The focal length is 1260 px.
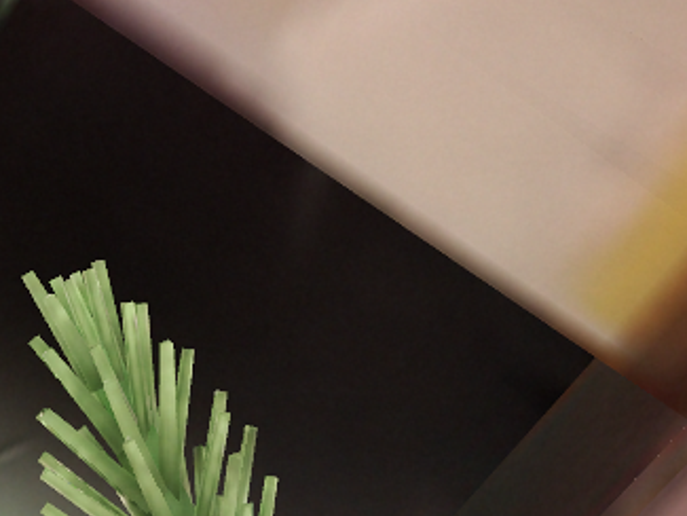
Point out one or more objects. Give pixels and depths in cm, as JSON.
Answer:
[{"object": "green pine sprig", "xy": [108, 379], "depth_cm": 10.4}]

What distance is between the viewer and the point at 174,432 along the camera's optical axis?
10.6cm

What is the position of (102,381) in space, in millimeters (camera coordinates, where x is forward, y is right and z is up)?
(105, -20, -10)

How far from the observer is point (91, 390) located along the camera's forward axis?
0.106m

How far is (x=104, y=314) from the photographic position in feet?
0.345

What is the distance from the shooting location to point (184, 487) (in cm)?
11.2

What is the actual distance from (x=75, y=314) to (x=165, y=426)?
0.012m

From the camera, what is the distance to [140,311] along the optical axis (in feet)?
0.353

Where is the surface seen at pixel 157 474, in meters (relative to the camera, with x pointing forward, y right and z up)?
(0.106, -0.016, -0.018)

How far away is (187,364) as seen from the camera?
10.9 centimetres

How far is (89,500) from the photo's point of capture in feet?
0.340

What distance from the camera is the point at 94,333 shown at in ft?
0.346
